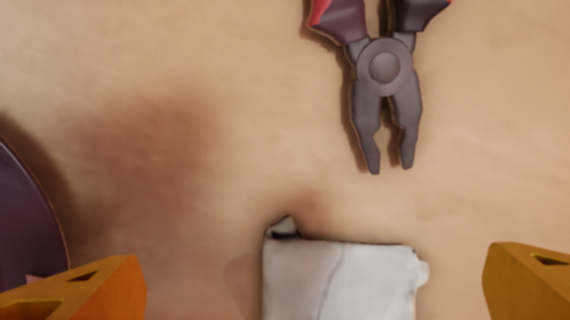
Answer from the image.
Looking through the camera, the spot at x=269, y=18 is about 7.8 inches away.
The estimated depth of the spot at x=431, y=292 from the camera is 9.9 inches.
The spot at x=287, y=298 appears at a camera distance of 9.2 inches.
